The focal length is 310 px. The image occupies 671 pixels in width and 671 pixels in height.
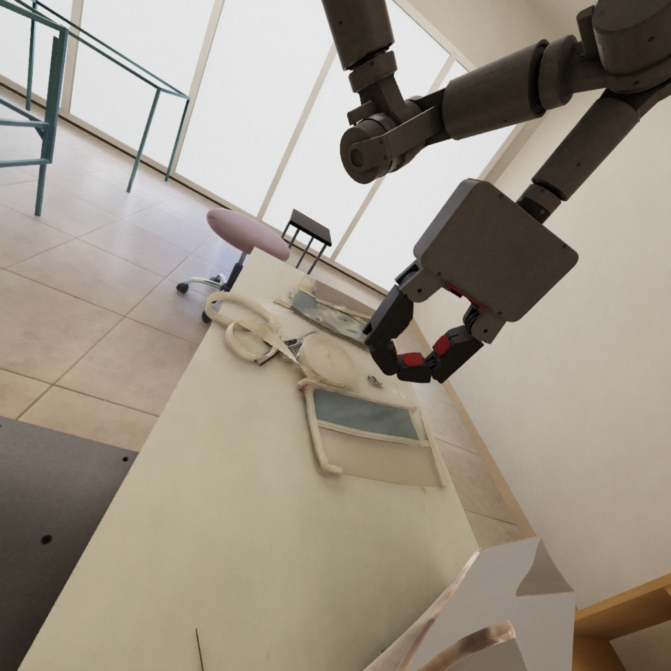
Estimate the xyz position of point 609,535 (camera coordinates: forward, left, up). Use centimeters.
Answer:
(138.3, -123.2, -90.2)

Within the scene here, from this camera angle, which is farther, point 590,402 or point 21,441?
point 590,402

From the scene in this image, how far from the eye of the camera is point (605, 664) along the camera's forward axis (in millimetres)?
1143

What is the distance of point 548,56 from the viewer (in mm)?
320

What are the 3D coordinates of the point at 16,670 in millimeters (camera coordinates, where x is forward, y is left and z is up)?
(348, 362, -380)

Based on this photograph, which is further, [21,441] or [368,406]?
[21,441]

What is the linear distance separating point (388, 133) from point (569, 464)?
1.95 metres

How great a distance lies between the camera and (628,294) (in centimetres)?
171.5

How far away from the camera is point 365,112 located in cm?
42.1

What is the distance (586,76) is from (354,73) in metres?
0.26

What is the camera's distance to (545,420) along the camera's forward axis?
1.83 m

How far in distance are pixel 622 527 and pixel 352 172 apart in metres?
1.88

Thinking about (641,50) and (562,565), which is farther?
(562,565)

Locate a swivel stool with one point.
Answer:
[229, 225]

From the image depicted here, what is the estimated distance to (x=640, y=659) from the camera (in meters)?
1.17

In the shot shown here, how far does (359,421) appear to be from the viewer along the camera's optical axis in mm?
429

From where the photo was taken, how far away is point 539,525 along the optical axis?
1.64m

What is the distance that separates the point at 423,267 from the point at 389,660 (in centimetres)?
35.6
